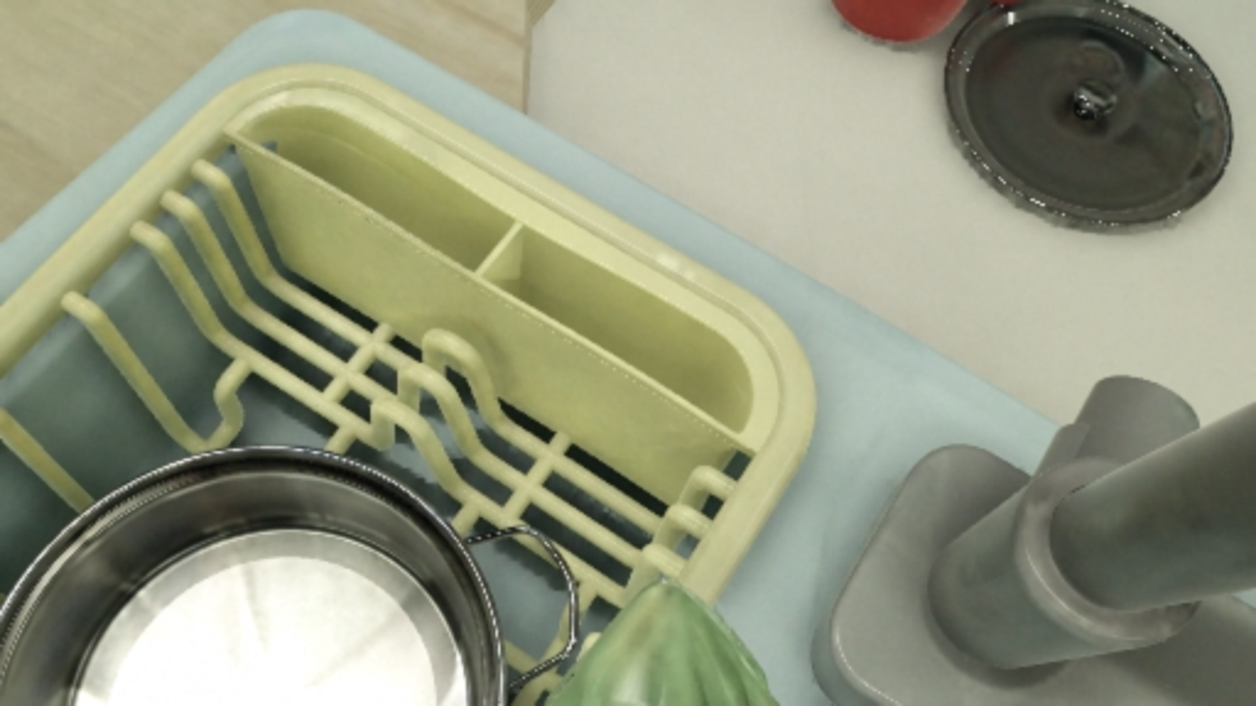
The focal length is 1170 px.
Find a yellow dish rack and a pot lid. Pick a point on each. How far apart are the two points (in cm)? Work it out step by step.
Yellow dish rack: at (521, 253), depth ≈ 24.7 cm
Pot lid: at (1132, 153), depth ≈ 38.7 cm
Gap across the image ≈ 19.4 cm
Depth gap = 38.7 - 24.7 = 14.0 cm
Straight-line distance = sqrt(gap across the image^2 + depth gap^2) = sqrt(19.4^2 + 14.0^2) = 23.9 cm
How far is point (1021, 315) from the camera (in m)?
0.360
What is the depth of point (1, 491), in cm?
23.3
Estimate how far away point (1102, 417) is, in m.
0.180
